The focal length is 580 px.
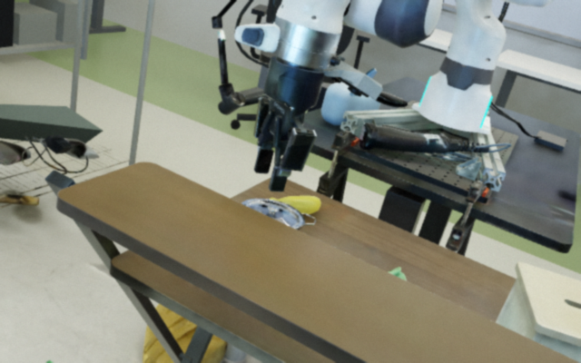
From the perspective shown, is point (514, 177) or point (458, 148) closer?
point (458, 148)

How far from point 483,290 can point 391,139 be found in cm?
36.1

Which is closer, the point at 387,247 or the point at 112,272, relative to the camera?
the point at 112,272

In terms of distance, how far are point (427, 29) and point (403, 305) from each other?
0.370 m

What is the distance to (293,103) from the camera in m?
0.753

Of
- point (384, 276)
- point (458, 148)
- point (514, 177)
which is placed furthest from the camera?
point (514, 177)

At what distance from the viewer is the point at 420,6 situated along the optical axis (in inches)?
28.34

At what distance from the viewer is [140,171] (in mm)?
690

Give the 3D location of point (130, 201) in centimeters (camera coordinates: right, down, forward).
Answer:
(-17.0, 2.2, 62.0)

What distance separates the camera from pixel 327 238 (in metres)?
0.926

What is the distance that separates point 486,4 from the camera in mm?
1253

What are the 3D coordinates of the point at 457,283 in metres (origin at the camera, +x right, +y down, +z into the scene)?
(0.255, 0.156, 0.891)

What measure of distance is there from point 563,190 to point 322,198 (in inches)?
22.47

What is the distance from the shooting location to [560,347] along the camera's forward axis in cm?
62.8

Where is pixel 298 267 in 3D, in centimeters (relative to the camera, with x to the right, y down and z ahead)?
(0.8, 8.5, 57.9)

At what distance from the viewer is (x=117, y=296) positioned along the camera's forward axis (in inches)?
70.31

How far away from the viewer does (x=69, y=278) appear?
71.39 inches

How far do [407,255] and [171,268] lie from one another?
49.3 cm

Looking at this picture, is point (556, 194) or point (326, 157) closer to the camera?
point (326, 157)

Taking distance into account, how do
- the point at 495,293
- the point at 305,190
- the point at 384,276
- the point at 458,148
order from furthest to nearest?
the point at 458,148, the point at 305,190, the point at 495,293, the point at 384,276

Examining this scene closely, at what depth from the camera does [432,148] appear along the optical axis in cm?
115.4

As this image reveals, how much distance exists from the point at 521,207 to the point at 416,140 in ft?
0.767

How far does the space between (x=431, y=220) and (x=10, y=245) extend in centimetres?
140.1
